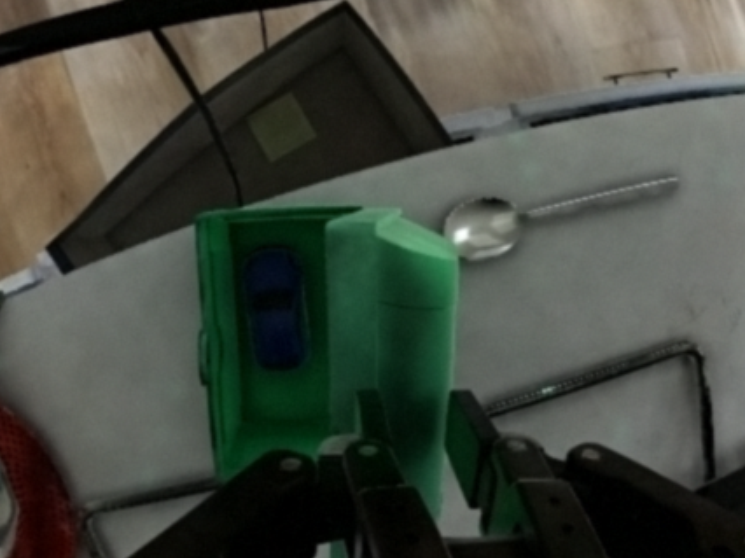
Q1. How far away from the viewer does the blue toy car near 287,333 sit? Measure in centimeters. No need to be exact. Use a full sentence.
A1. The blue toy car near 287,333 sits 28cm from the camera.

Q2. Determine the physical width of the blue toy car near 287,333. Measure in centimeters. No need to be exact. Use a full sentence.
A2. The blue toy car near 287,333 has a width of 3cm.

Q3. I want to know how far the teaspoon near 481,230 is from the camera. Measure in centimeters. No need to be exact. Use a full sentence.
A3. The z-distance from the camera to the teaspoon near 481,230 is 28cm.

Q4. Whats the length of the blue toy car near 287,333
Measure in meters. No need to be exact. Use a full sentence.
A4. In real life, the blue toy car near 287,333 is about 0.07m long.

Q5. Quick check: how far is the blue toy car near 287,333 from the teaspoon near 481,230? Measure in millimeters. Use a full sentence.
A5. Taking depth into account, the blue toy car near 287,333 and the teaspoon near 481,230 are 124mm apart.

